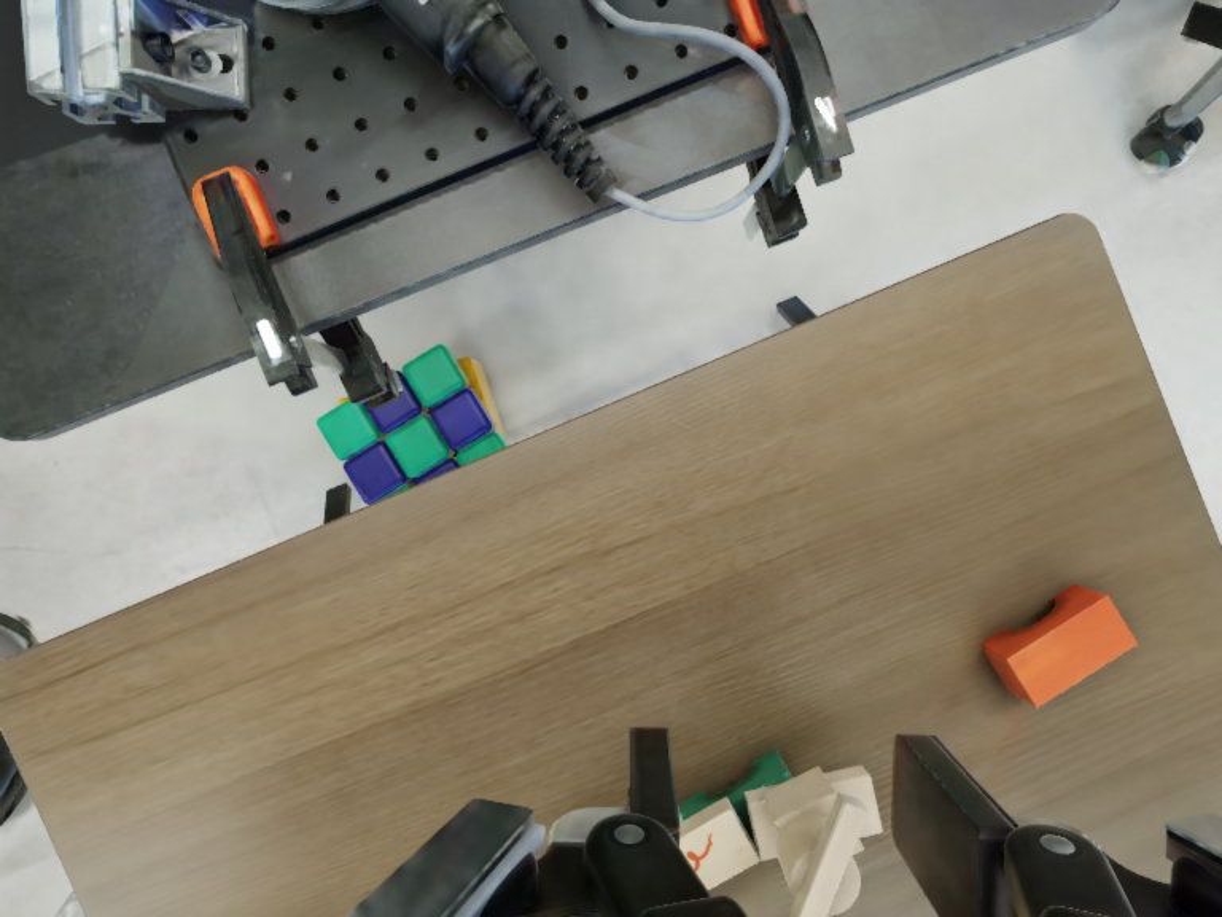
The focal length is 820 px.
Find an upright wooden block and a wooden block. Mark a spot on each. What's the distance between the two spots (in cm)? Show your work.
Upright wooden block: at (805, 828), depth ~ 34.6 cm
Wooden block: at (783, 799), depth ~ 37.2 cm
Gap in the image plane ~ 0.4 cm
Depth gap = 37.2 - 34.6 = 2.6 cm
Distance = sqrt(gap in the image plane**2 + depth gap**2) = sqrt(0.4**2 + 2.6**2) = 2.6 cm
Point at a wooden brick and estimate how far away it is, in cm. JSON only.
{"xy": [828, 854], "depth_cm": 31.8}
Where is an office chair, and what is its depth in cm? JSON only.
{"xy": [1167, 126], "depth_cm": 103.6}
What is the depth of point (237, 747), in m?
0.430
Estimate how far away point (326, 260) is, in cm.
39.9
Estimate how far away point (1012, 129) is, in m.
1.108
